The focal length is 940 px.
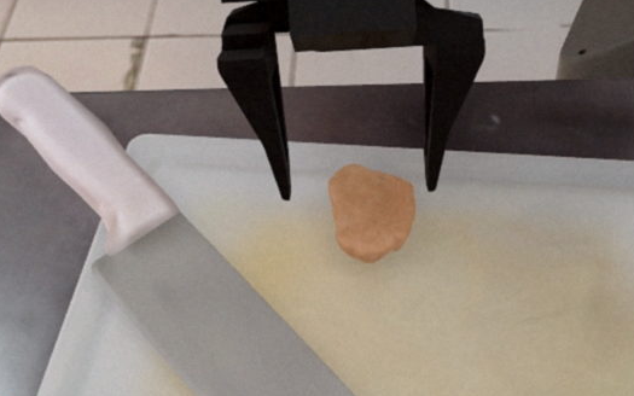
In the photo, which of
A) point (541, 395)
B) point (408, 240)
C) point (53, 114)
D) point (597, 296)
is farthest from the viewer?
point (53, 114)

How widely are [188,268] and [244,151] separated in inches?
3.13

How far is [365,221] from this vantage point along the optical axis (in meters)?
0.427

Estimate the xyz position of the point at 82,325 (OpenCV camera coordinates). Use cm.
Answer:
(-10.4, 5.7, 42.0)

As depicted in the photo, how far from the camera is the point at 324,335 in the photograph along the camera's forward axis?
40.7 centimetres

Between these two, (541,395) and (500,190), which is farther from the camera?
(500,190)

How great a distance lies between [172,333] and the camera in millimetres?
407

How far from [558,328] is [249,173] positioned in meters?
0.170

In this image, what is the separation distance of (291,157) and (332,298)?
89 millimetres

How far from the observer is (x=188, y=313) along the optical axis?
16.28 inches

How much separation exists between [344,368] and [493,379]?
0.062m

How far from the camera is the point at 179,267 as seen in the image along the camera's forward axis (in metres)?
0.429

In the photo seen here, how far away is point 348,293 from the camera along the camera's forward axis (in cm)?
42.0

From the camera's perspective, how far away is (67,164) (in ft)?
1.521

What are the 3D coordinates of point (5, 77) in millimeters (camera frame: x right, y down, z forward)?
(-166, -64, 505)

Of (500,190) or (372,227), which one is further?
(500,190)

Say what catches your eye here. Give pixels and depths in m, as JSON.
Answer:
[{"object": "flat tan chicken", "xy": [377, 215], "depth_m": 0.431}]

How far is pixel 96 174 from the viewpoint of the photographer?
0.456 metres
